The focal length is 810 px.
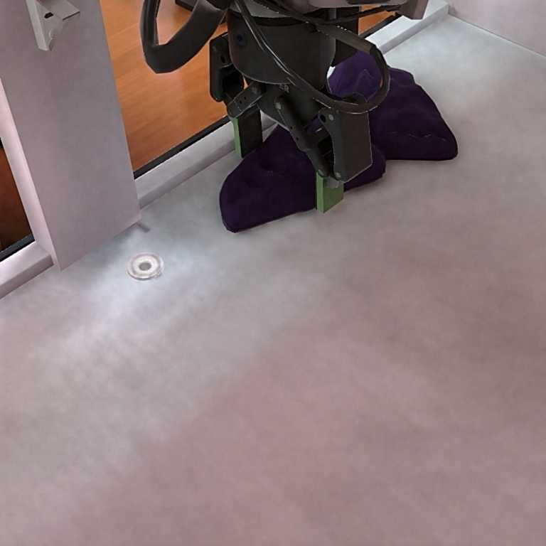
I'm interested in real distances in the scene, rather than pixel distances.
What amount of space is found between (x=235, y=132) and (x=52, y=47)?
0.203 m

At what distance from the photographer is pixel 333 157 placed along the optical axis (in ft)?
1.951

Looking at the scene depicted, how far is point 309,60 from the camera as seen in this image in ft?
1.782

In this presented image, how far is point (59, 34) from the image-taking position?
0.475m

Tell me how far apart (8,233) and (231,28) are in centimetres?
71.0

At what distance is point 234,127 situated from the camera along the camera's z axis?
66.1cm

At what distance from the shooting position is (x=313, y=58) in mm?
544

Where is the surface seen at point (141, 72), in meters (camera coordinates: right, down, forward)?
(-0.230, -0.352, 1.418)

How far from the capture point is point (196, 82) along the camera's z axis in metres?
1.395

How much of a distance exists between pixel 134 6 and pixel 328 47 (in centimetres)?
112.5

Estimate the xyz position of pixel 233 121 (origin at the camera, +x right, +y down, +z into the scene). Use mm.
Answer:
(-32, -123, 658)

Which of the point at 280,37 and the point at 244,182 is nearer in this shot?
the point at 280,37

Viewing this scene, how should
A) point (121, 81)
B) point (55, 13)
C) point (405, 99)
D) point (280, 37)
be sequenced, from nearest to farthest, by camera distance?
1. point (55, 13)
2. point (280, 37)
3. point (405, 99)
4. point (121, 81)

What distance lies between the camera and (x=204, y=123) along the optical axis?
1.316m

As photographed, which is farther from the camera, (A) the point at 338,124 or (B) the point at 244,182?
(B) the point at 244,182

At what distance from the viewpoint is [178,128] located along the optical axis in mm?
1308

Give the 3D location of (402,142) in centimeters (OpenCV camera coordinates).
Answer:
(11.0, -11.1, 68.9)

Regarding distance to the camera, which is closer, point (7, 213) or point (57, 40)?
point (57, 40)

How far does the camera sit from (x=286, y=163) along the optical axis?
66.3cm

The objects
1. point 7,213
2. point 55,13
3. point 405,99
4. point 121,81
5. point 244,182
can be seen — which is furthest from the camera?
point 121,81

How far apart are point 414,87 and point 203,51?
0.796 metres

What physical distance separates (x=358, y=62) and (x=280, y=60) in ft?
1.041

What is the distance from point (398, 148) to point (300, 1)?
0.218 m
